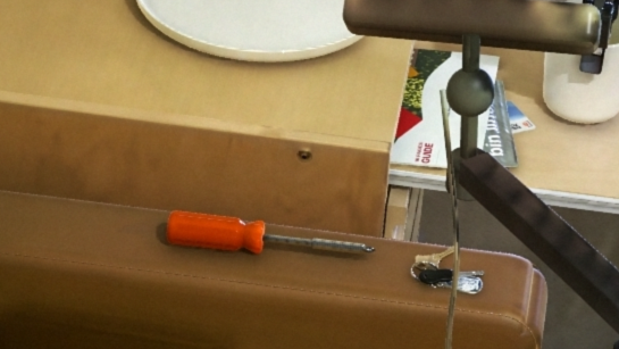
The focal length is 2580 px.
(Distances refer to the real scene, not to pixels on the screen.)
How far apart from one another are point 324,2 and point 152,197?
298 millimetres

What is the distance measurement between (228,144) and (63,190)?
179 millimetres

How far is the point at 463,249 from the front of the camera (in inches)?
93.89

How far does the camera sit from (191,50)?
101.50 inches

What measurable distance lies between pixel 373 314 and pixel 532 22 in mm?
653

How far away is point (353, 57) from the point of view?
2588 millimetres

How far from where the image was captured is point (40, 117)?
2.479 metres

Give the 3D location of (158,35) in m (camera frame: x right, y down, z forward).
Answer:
(-0.152, -0.139, 2.597)

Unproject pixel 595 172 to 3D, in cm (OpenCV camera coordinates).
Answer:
(27.9, -0.2, 250.6)

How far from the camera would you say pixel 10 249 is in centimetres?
235.2

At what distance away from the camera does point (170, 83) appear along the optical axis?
2.525 metres

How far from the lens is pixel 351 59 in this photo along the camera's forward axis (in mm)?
2584

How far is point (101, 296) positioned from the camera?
2.354 m

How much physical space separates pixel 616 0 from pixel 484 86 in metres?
0.747
